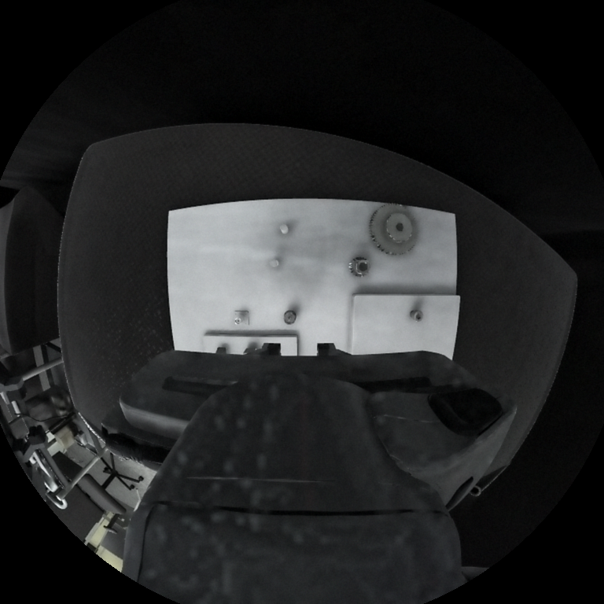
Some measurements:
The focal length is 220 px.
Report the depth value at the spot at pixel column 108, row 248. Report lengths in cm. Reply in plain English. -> The spot at pixel column 108, row 248 has a depth from the camera of 25.1 cm.
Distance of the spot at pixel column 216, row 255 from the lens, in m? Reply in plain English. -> The z-distance from the camera to the spot at pixel column 216, row 255 is 0.250 m.
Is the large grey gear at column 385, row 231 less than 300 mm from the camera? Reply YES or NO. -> YES
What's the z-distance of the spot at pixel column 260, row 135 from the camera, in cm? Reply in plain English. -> Looking through the camera, the spot at pixel column 260, row 135 is about 23.1 cm away.
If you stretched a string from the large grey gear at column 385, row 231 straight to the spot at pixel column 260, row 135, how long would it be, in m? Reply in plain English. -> The large grey gear at column 385, row 231 and the spot at pixel column 260, row 135 sit about 0.201 m from each other.
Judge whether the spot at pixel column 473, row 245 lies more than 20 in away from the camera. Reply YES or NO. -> NO
